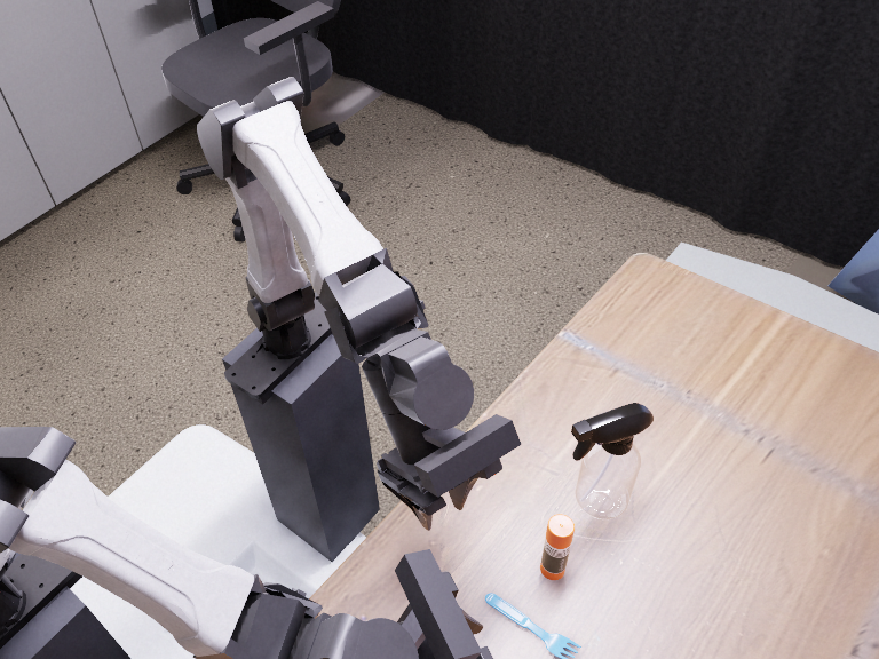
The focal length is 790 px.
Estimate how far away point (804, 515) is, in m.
0.890
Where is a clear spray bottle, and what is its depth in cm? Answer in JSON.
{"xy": [596, 484], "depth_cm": 85.8}
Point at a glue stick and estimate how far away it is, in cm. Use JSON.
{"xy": [559, 561], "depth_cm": 84.0}
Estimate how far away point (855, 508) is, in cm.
88.8
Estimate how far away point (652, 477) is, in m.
0.944
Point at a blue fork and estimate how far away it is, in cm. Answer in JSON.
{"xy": [500, 604], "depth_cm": 86.1}
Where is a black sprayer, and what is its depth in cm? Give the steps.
Pixel: (590, 433)
Endpoints: (576, 445), (653, 420)
Span in pixels = sqrt((653 - 576)^2 + (445 - 420)^2) = 81 px
Real span ≈ 8.0 cm
Depth = focal length * real span / span in pixels = 790 * 8.0 / 81 = 78.0 cm
